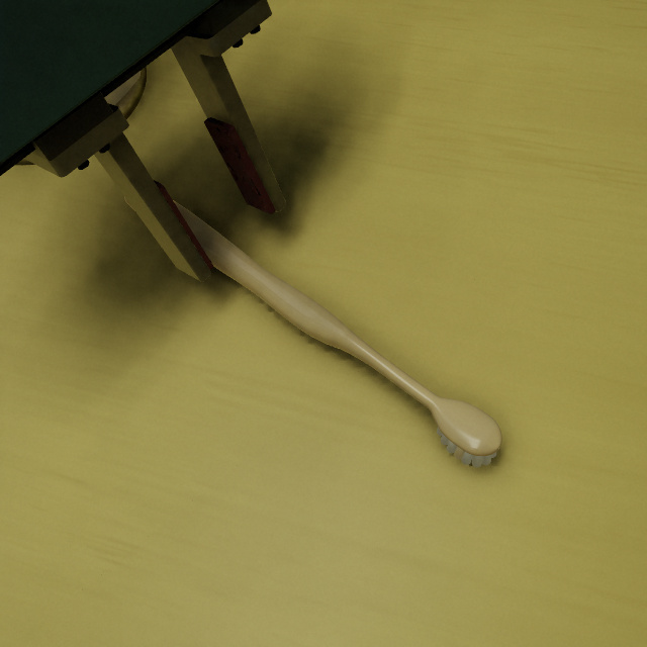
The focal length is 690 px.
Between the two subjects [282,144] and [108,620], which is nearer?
[108,620]

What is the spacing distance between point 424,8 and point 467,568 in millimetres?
275

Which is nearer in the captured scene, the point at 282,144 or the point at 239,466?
the point at 239,466

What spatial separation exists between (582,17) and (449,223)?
0.471ft

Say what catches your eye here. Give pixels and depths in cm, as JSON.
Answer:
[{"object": "round coaster", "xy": [128, 100], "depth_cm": 33.3}, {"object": "wooden toothbrush", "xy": [470, 436], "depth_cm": 22.4}]

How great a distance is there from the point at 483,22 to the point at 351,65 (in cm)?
7.1

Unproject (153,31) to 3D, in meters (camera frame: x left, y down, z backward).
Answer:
(0.048, -0.082, -0.195)

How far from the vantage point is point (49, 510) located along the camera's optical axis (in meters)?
0.241

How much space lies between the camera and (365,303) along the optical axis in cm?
27.1

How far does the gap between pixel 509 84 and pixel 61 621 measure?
0.940 ft

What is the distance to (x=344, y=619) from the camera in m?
0.215

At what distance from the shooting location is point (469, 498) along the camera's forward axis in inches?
9.05

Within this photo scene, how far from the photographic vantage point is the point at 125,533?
0.769 feet

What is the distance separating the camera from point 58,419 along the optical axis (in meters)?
0.258

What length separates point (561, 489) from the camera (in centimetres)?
22.9

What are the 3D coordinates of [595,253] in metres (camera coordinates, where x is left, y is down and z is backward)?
(-0.107, -0.028, -0.273)

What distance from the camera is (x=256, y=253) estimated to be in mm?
287
